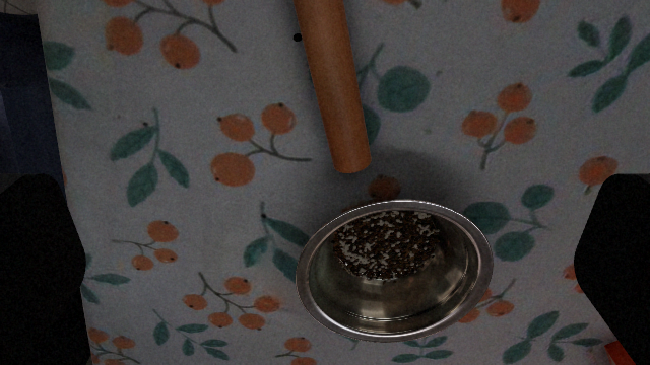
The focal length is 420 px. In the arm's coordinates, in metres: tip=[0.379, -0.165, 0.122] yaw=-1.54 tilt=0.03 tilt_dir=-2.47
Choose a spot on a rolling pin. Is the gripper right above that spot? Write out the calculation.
Rolling pin: at (346, 130)
Where the gripper would land: (321, 18)
Offset right in the picture ≈ 0.014 m
Offset up in the picture ≈ -0.062 m
Picture right, in the arm's axes = (cos(yaw), sin(yaw)) = (cos(-1.54), sin(-1.54)) = (0.031, -1.000)
Picture up, in the arm's axes = (-sin(yaw), cos(yaw)) = (1.000, 0.031)
Move = offset right × picture right + offset up × picture up = 0.014 × (0.031, -1.000) + (-0.062) × (1.000, 0.031) = (-0.062, -0.016) m
New position = tip + move = (0.379, -0.165) + (-0.062, -0.016) = (0.317, -0.181) m
Distance to move = √((-0.062)² + (-0.016)²) = 0.064 m
Lined up (within 0.02 m)? 0.064 ≥ 0.02, so no
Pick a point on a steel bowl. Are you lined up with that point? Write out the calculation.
Steel bowl: at (374, 312)
Where the gripper would land: (321, 18)
Offset right in the picture ≈ 0.040 m
Offset up in the picture ≈ -0.217 m
Picture right, in the arm's axes = (cos(yaw), sin(yaw)) = (cos(-1.54), sin(-1.54)) = (0.031, -1.000)
Picture up, in the arm's axes = (-sin(yaw), cos(yaw)) = (1.000, 0.031)
Move = offset right × picture right + offset up × picture up = 0.040 × (0.031, -1.000) + (-0.217) × (1.000, 0.031) = (-0.216, -0.047) m
New position = tip + move = (0.379, -0.165) + (-0.216, -0.047) = (0.163, -0.212) m
Distance to move = √((-0.216)² + (-0.047)²) = 0.221 m
Lined up (within 0.02 m)? 0.221 ≥ 0.02, so no
